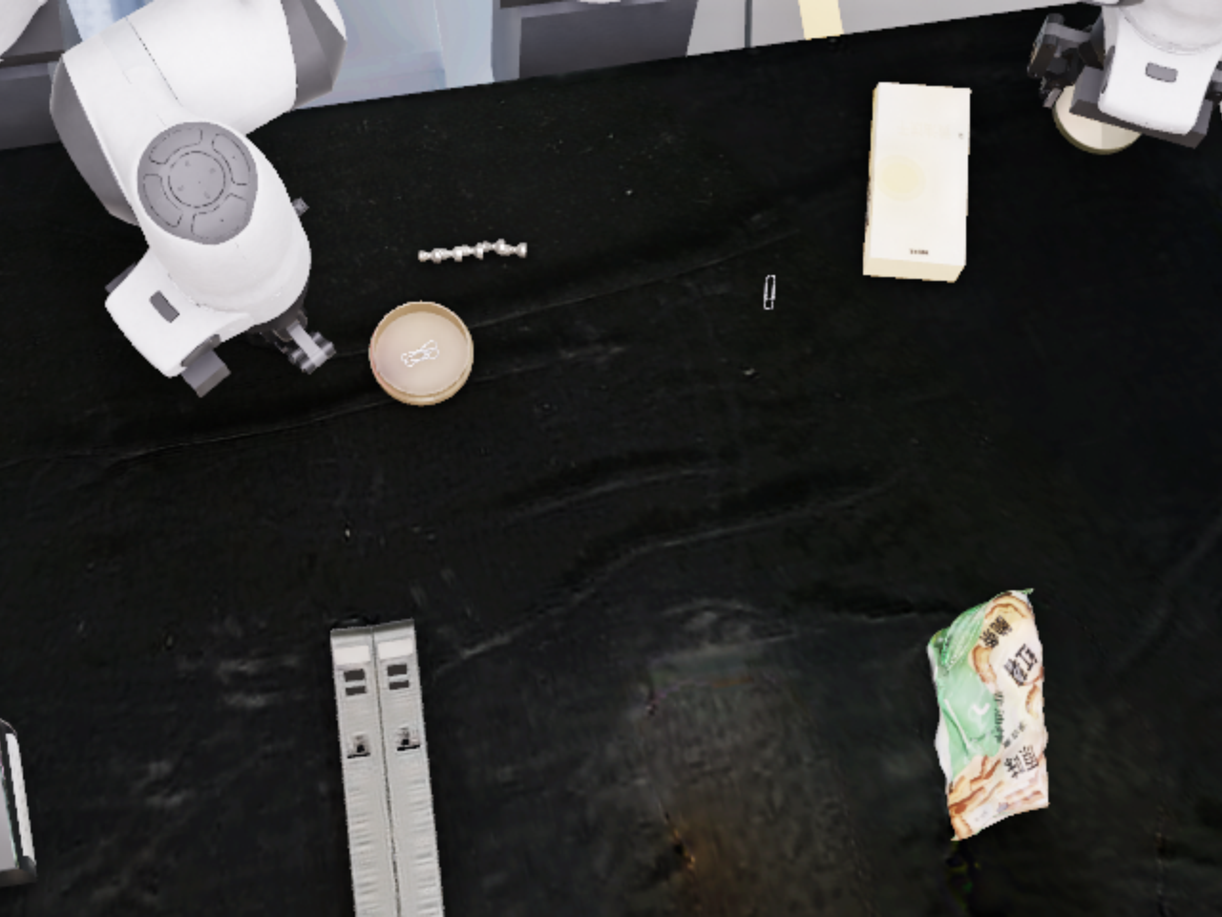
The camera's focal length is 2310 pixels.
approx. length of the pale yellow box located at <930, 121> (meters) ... 0.15
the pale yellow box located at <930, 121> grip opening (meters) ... 0.08
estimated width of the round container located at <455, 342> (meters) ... 0.08
